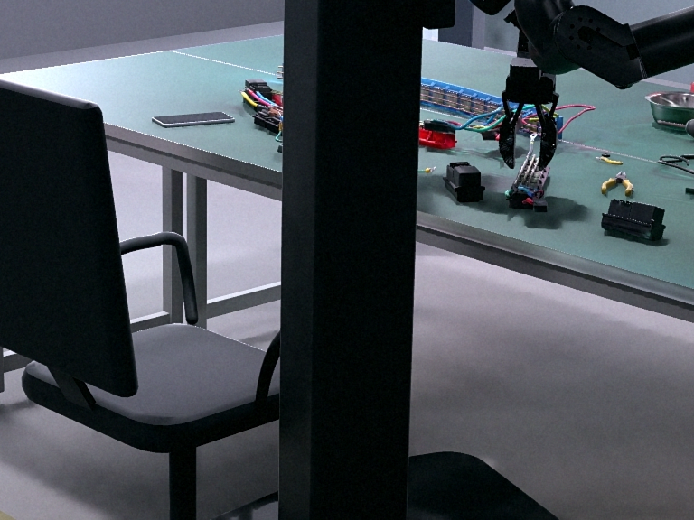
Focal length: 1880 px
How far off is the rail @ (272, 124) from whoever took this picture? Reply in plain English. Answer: Looks like 3.62 metres.
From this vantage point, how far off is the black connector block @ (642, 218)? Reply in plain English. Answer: Looks like 2.96 metres.
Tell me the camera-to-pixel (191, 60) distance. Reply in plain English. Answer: The depth is 4.34 metres.
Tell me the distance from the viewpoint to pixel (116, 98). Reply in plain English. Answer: About 3.91 metres from the camera.
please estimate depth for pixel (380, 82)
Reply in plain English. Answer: About 2.70 metres from the camera.
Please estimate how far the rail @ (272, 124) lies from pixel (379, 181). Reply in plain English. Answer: The distance is about 0.91 metres.
